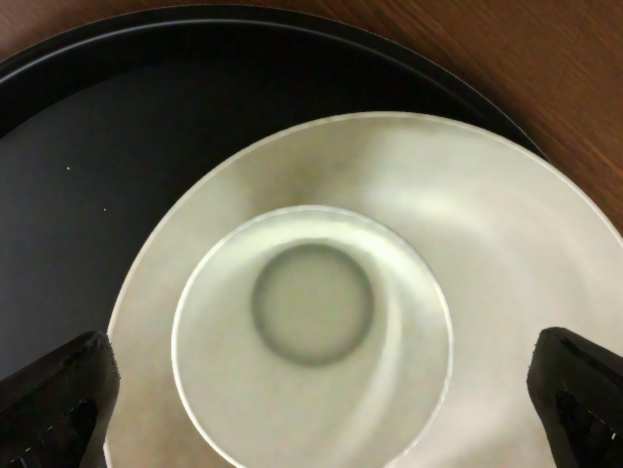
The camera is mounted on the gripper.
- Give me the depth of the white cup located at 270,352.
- Around 20 cm.
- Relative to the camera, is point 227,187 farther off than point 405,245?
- yes
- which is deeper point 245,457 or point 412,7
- That would be point 412,7.
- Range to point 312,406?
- About 17 cm from the camera.
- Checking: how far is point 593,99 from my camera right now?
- 22 cm.
